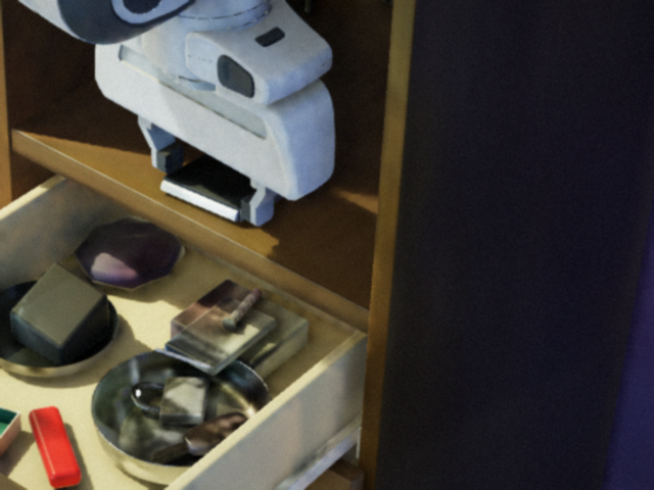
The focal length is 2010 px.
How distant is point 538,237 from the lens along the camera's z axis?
1.489m

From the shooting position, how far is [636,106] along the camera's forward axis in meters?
1.543

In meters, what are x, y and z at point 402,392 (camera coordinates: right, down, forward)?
(0.052, 0.103, 1.402)

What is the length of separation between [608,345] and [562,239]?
211 millimetres

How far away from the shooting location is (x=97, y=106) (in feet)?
5.021

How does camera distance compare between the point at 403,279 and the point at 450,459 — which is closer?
the point at 403,279

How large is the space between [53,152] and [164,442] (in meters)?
0.236

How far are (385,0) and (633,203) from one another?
0.875ft

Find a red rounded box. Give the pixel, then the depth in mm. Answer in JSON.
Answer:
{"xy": [45, 419], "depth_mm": 1405}

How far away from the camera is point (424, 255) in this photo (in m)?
1.343

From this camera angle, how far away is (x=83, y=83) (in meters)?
1.553

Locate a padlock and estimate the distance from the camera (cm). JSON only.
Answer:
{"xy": [176, 407], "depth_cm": 142.6}

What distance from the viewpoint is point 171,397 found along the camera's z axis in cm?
143.5

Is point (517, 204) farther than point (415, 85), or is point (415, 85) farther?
point (517, 204)

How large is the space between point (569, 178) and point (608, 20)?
0.126m

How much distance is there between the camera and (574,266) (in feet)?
5.163

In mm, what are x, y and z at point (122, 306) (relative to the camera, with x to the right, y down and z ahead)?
(-156, 47, 1533)

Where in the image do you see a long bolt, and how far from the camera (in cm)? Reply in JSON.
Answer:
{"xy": [231, 320], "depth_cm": 145.8}

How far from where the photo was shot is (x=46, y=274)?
58.67 inches

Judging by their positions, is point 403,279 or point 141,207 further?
point 141,207

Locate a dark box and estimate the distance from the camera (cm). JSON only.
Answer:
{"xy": [63, 315], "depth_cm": 147.0}
